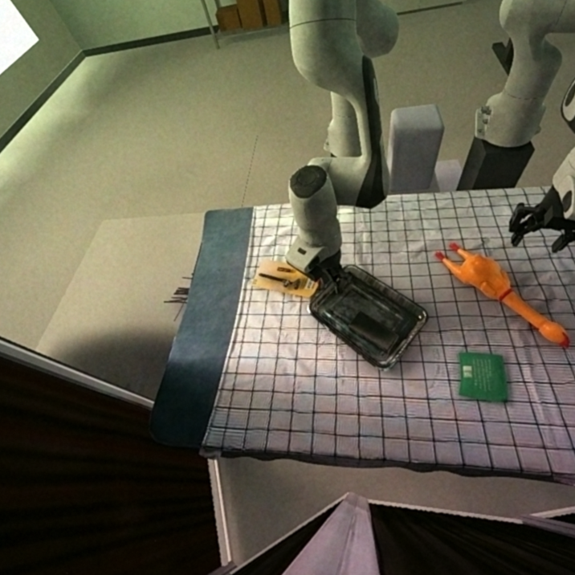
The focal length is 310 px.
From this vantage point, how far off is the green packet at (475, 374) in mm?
649
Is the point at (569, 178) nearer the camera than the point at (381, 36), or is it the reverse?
point at (569, 178)
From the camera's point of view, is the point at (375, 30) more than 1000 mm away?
No.
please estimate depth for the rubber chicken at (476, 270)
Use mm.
710
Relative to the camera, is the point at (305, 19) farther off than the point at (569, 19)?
No.
